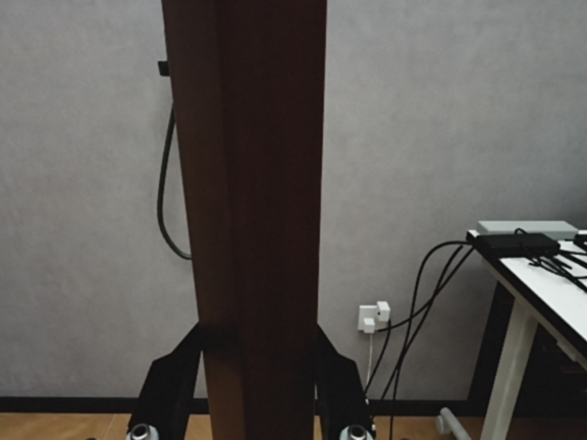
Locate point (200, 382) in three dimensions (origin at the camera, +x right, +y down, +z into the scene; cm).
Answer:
(-31.4, 54.5, 128.7)

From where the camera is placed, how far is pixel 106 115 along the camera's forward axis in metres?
0.940

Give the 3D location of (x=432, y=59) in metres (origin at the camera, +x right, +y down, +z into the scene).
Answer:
(0.322, -0.374, 0.921)

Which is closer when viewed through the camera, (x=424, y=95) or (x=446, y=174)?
(x=424, y=95)

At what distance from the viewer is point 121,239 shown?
1.073 metres

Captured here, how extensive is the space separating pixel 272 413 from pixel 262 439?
1.2 cm

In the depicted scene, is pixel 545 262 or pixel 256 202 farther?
pixel 545 262

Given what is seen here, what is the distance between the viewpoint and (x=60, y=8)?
0.847 metres

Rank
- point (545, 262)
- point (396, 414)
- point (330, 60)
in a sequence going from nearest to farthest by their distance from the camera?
point (545, 262) → point (330, 60) → point (396, 414)

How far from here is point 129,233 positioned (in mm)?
1067

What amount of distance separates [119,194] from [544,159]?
3.643 feet

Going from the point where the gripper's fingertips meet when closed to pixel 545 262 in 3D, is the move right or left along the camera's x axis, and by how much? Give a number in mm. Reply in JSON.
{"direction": "right", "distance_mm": 507}

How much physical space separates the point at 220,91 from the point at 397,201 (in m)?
1.005

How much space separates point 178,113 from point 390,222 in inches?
39.61

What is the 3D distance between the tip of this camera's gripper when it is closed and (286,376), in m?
0.035

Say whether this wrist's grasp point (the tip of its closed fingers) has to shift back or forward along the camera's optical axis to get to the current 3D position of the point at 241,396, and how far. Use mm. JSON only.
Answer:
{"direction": "back", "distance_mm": 35}

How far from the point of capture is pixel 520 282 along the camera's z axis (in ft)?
2.436

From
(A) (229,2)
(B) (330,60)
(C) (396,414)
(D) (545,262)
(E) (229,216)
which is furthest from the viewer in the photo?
(C) (396,414)

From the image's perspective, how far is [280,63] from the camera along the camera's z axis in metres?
0.100

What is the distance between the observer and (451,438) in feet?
4.214

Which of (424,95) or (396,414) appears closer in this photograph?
(424,95)

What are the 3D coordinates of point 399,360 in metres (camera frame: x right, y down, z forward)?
(0.279, 0.370, 1.041)

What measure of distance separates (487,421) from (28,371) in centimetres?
138.4

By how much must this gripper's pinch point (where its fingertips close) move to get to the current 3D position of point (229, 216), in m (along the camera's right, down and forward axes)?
(-0.002, -0.047, -0.064)

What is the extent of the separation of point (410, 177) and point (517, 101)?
300mm

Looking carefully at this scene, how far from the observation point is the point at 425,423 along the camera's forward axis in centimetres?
133.3

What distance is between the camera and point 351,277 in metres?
1.145
